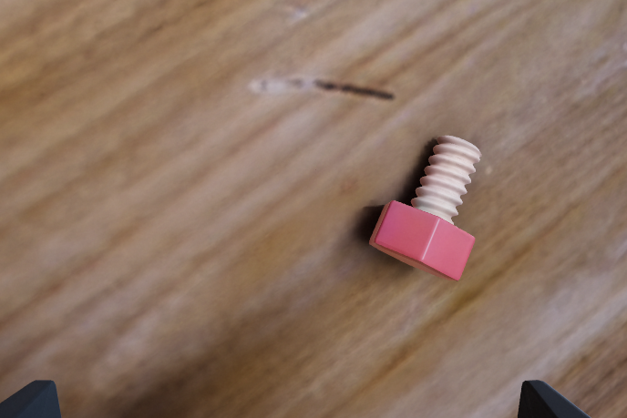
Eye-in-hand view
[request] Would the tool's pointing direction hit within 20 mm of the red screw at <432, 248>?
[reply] No
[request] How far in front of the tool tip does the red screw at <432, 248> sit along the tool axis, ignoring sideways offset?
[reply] 5.9 cm
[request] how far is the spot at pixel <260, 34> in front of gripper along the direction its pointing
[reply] 7.5 cm
